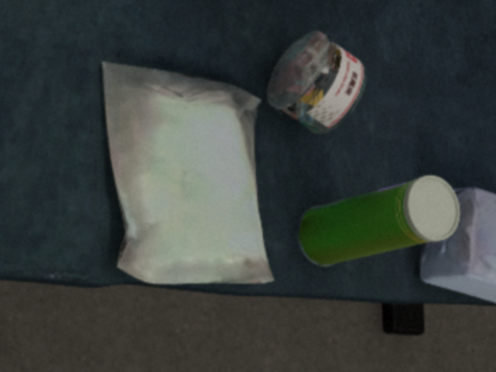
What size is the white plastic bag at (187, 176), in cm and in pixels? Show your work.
Actual span ~ 23.3 cm
Edge pixels: (180, 73), (195, 283)
Span in the image = sqrt((195 - 180)**2 + (283 - 73)**2) = 211 px
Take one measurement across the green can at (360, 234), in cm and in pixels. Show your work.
Actual span ~ 6.6 cm
Edge pixels: (351, 198), (366, 256)
Span in the image = sqrt((366 - 351)**2 + (256 - 198)**2) = 60 px
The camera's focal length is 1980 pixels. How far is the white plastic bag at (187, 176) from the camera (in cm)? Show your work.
Depth = focal length * actual span / span in the image = 1980 * 23.3 / 211 = 218.6 cm
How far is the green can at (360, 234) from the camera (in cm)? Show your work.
Depth = focal length * actual span / span in the image = 1980 * 6.6 / 60 = 217.8 cm
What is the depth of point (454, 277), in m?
2.228
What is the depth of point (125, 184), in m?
2.077
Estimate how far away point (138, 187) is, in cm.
207.1
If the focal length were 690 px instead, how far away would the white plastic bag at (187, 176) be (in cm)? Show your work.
Depth = focal length * actual span / span in the image = 690 * 23.3 / 211 = 76.2 cm
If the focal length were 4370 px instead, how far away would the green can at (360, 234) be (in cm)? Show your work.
Depth = focal length * actual span / span in the image = 4370 * 6.6 / 60 = 480.7 cm
